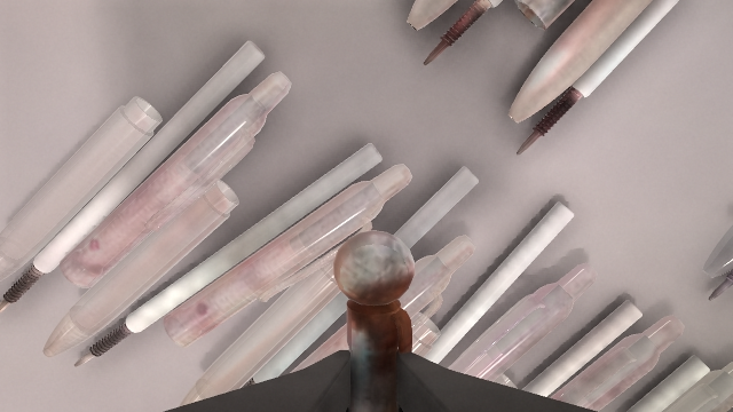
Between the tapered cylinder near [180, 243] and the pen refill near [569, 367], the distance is 0.116 meters.
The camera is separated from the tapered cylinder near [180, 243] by 0.164 meters.
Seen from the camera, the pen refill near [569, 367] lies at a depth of 0.178 meters.
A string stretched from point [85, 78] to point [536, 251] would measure 0.131 meters.
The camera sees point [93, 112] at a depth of 0.167 meters.
